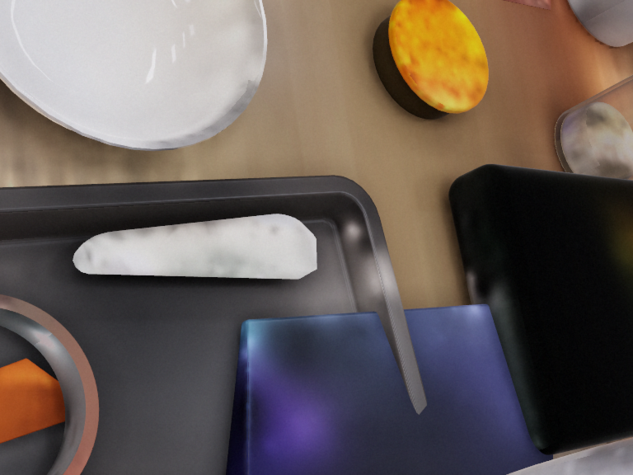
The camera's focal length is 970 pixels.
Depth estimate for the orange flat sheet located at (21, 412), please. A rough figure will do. 0.40 m
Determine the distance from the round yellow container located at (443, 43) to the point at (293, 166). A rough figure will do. 0.14 m
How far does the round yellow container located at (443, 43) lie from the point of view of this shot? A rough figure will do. 0.60 m
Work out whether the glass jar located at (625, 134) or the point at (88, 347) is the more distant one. the glass jar located at (625, 134)
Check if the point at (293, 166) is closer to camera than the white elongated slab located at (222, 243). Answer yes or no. no
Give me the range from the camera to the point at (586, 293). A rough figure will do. 0.58 m
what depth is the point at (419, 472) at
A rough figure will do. 0.49 m
